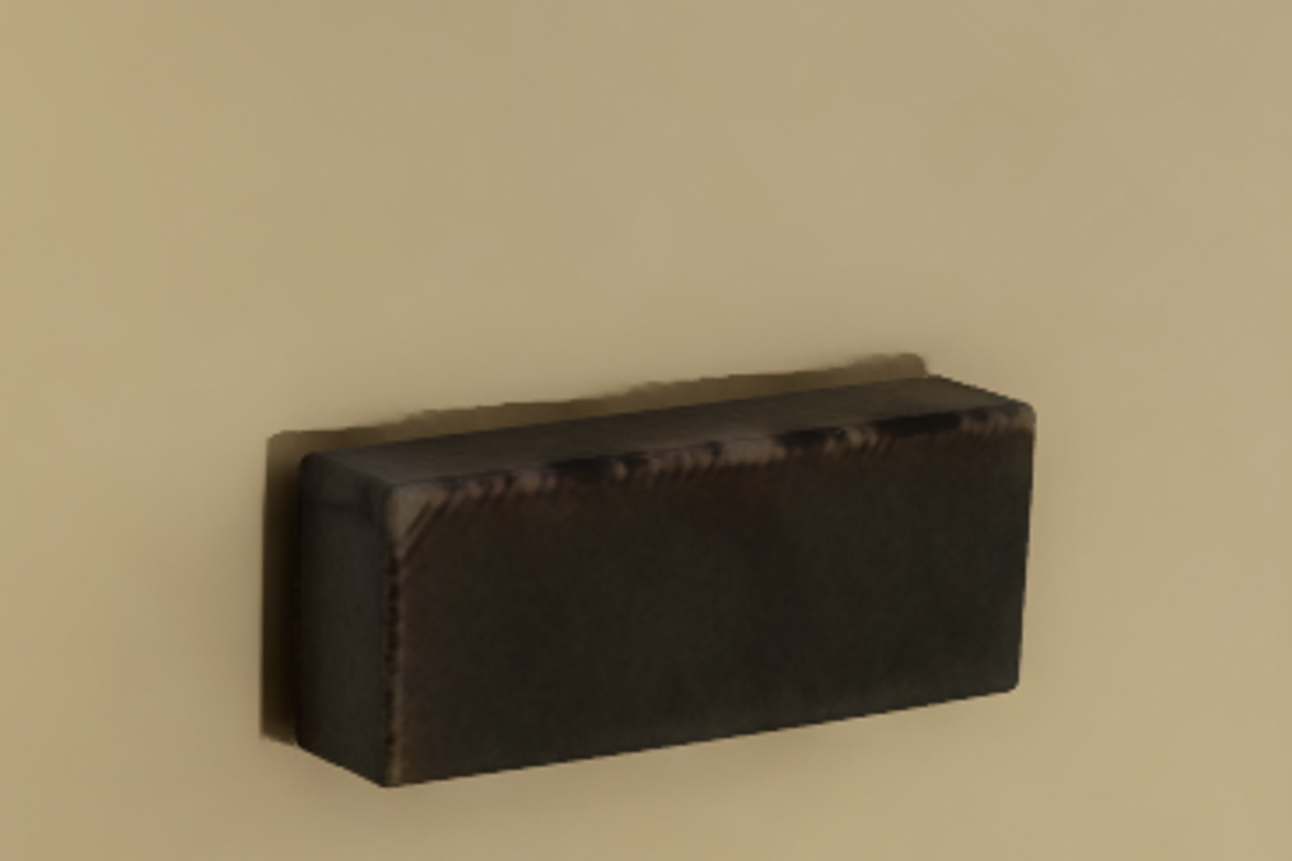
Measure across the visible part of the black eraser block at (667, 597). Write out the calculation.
Actual span ≈ 5.4 cm
Endpoints: (644, 410), (686, 745)
Span in pixels = sqrt((686 - 644)^2 + (745 - 410)^2) = 338 px
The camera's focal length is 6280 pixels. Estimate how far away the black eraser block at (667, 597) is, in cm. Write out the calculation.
Distance = focal length * actual span / span in pixels = 6280 * 5.4 / 338 = 100.3 cm
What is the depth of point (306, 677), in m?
0.989
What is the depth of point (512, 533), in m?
0.975
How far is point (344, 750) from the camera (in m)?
0.981
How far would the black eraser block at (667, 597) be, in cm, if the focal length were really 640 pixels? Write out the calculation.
Distance = focal length * actual span / span in pixels = 640 * 5.4 / 338 = 10.2 cm
